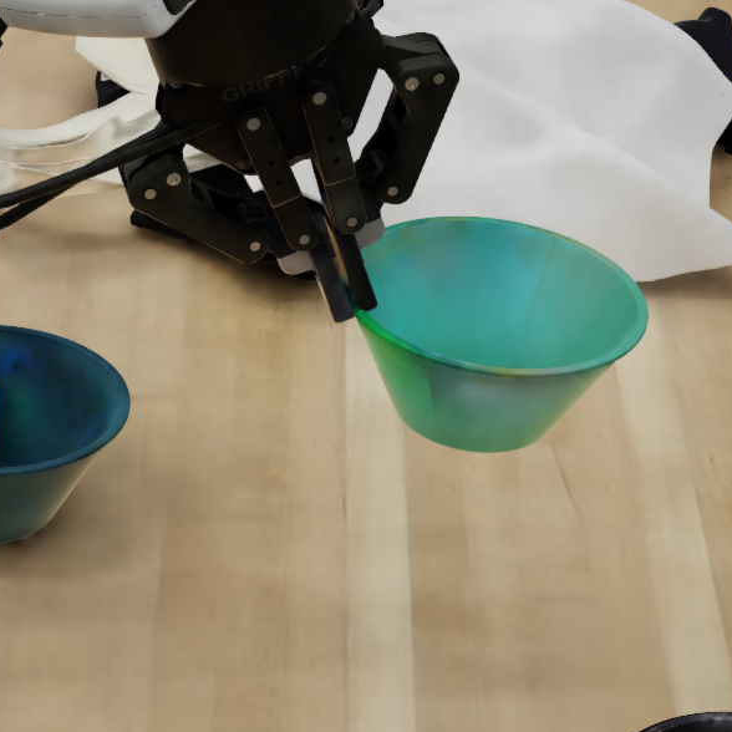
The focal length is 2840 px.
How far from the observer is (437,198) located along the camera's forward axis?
143.1 cm

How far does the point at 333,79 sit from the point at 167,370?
344 mm

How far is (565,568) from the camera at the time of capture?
1.220 m

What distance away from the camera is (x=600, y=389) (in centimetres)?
135.5

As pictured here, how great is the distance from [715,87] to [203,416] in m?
0.373

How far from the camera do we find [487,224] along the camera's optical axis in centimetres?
114.7

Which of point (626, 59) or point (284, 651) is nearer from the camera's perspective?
point (284, 651)

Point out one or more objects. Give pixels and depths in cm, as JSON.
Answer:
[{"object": "green bowl", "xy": [530, 310], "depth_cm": 114.7}]

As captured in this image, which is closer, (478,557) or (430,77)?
(430,77)

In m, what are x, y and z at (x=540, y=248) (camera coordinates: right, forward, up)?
(0.070, 1.145, 0.047)

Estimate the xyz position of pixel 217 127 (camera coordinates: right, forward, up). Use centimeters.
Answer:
(-5.3, 101.4, 8.5)

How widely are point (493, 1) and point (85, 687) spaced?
0.542 meters

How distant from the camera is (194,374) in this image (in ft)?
4.371

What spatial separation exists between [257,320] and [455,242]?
0.254 m

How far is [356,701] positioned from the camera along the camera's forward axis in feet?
3.691

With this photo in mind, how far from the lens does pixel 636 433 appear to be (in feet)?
4.338

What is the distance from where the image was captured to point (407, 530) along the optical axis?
1234 millimetres
